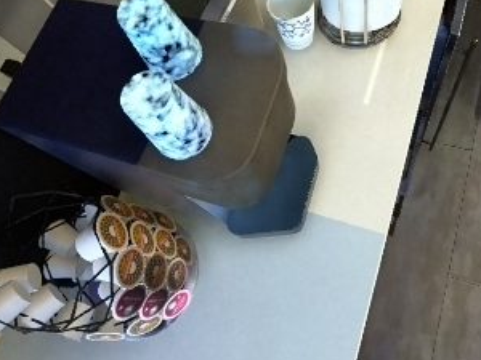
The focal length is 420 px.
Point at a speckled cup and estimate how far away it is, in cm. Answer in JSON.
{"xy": [175, 60], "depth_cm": 44.2}
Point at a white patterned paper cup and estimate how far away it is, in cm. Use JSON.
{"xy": [297, 8], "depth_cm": 81.6}
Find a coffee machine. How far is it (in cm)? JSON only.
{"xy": [109, 146], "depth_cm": 45.0}
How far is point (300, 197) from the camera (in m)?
0.68
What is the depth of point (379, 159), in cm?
72.1
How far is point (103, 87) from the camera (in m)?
0.48
